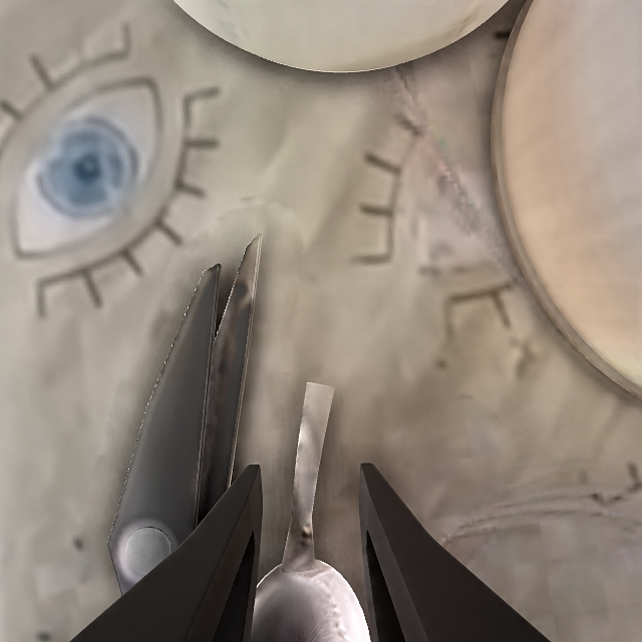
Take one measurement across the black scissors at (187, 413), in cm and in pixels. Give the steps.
Real size ≈ 2.5 cm
Edges: (148, 402), (237, 428)
Size in pixels = √((237 - 148)² + (428 - 402)²) = 93 px
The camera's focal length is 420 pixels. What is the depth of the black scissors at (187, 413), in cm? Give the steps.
Depth = focal length × real size / size in pixels = 420 × 2.5 / 93 = 11.3 cm
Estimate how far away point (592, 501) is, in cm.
12.1
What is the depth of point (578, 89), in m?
0.085
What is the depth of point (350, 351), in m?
0.122
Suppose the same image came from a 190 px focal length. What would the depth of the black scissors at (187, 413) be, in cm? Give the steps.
Depth = focal length × real size / size in pixels = 190 × 2.5 / 93 = 5.1 cm
